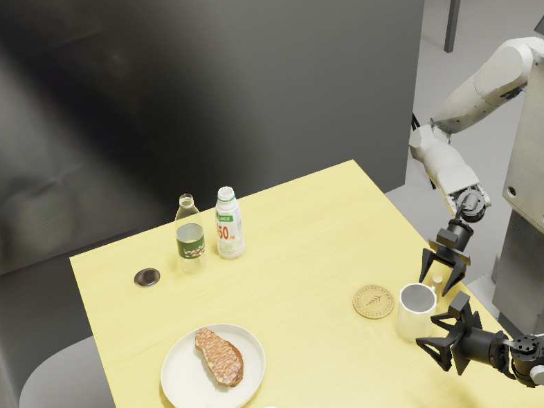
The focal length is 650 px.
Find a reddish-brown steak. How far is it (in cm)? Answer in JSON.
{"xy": [227, 371], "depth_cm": 133.0}
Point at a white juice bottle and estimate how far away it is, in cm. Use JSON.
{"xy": [229, 233], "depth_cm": 156.9}
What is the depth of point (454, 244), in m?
1.412
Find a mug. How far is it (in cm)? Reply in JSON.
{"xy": [424, 299], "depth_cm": 146.9}
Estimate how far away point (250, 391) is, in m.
1.327
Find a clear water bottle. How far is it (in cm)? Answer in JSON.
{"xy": [194, 225], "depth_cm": 148.1}
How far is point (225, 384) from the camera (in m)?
1.311
